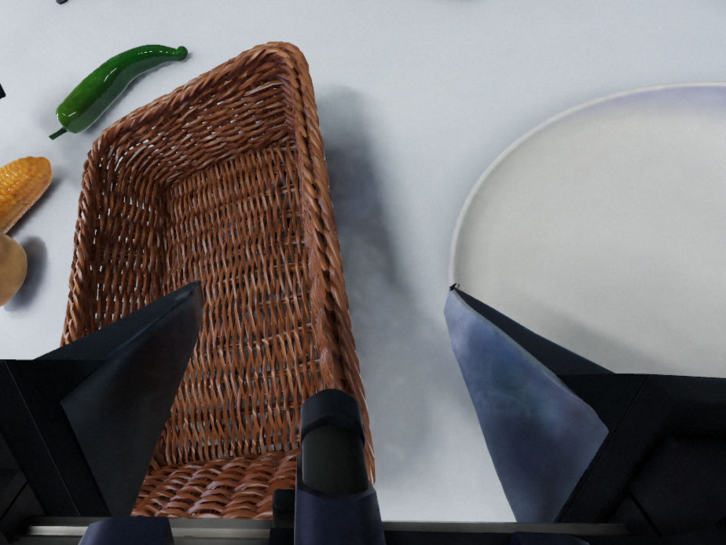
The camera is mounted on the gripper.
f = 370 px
The brown wicker basket at pixel (251, 473) is positioned to the gripper's left.
The approach-axis offset between the TCP and the green vegetable is 13 inches.
The lateral correction needed for pixel (583, 228) is to the right.
Counting only the direction the gripper points, pixel (583, 228) is ahead of the jaw tips by 3 inches.
Depth aside, aligning with the green vegetable needs a move of 9 inches to the left and 2 inches up.
